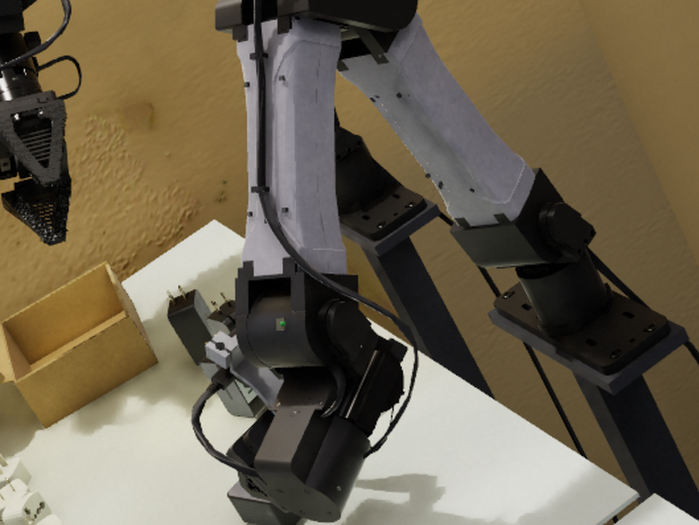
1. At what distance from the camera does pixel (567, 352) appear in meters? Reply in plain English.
Pixel (567, 352) has a depth from the camera of 1.54 m.
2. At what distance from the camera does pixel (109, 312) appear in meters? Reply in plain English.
Pixel (109, 312) has a depth from the camera of 2.04 m.
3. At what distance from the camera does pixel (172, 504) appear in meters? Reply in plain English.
Pixel (172, 504) has a depth from the camera of 1.64 m.
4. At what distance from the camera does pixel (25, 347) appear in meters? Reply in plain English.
Pixel (25, 347) has a depth from the camera of 2.03 m.
